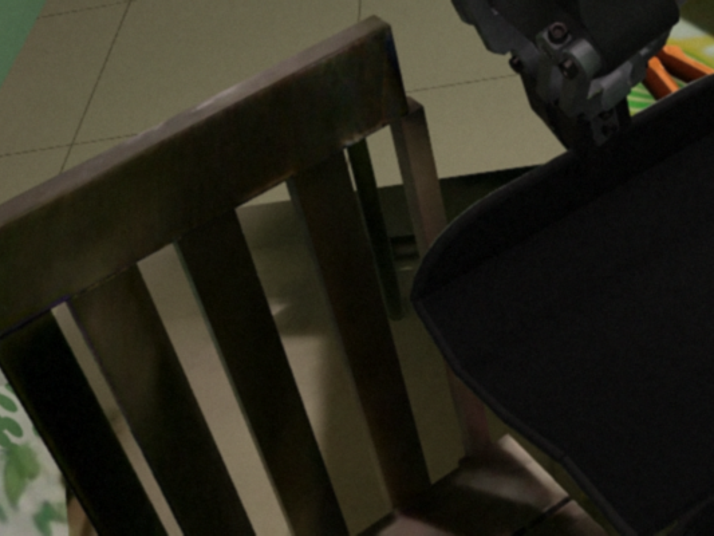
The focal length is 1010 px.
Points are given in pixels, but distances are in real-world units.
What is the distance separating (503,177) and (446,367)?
91.4 centimetres

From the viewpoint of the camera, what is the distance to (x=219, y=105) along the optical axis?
1.909 feet

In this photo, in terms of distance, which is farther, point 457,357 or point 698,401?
point 457,357

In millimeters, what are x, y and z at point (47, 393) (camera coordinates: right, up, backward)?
(-189, -76, -617)

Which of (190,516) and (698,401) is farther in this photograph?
(190,516)

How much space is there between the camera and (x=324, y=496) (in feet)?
2.670

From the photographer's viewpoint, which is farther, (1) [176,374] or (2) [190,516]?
(2) [190,516]

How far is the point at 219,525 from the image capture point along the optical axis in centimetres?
76.4

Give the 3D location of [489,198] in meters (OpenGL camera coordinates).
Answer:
(0.047, 0.025, -0.359)

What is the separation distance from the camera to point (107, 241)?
1.910 feet

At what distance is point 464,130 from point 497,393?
1501mm

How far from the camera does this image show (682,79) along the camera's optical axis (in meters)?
0.666

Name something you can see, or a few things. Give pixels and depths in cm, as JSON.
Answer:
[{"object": "wooden chair", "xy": [137, 178], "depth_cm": 57.1}]

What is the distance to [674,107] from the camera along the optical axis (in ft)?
1.252

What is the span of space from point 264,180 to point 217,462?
22.7 cm

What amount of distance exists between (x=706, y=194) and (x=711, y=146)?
0.072ft

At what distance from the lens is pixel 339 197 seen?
0.658 m

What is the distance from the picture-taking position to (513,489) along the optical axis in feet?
2.824
